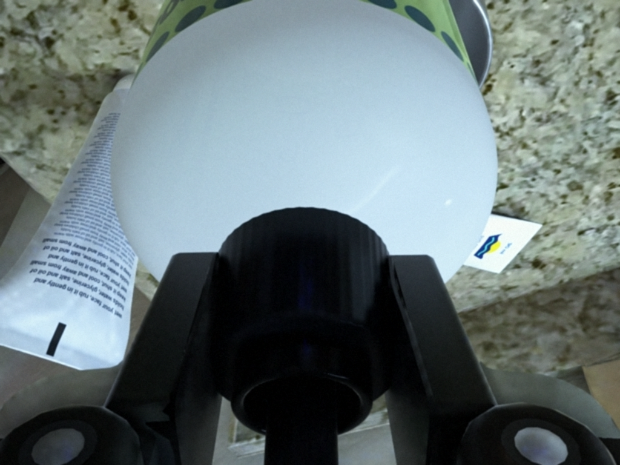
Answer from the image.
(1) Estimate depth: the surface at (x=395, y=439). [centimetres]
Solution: Roughly 8.3 centimeters.
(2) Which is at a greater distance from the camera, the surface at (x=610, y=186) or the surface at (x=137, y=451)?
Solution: The surface at (x=610, y=186).
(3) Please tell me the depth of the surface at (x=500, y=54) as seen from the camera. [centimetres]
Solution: Roughly 37.1 centimeters.
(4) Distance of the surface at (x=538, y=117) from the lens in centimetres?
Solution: Roughly 40.3 centimeters.
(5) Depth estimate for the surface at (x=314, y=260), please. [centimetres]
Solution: Roughly 8.1 centimeters.
